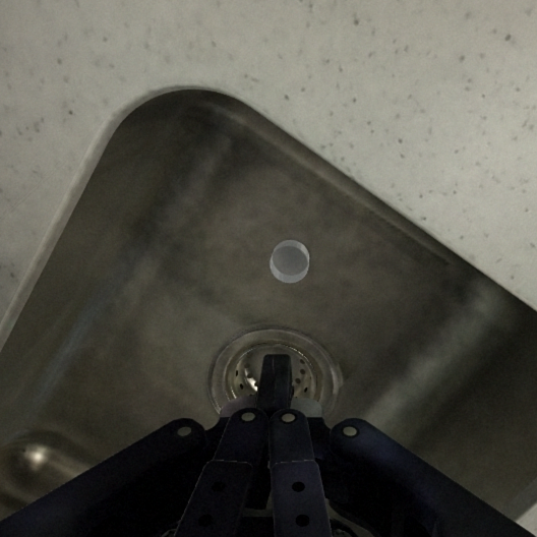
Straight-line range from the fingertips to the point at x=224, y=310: 18 centimeters.
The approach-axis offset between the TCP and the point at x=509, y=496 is 3 centimeters.
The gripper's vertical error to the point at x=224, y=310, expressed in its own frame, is 4 centimeters down.
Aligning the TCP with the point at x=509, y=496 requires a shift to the right.
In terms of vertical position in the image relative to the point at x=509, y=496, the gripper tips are further up.
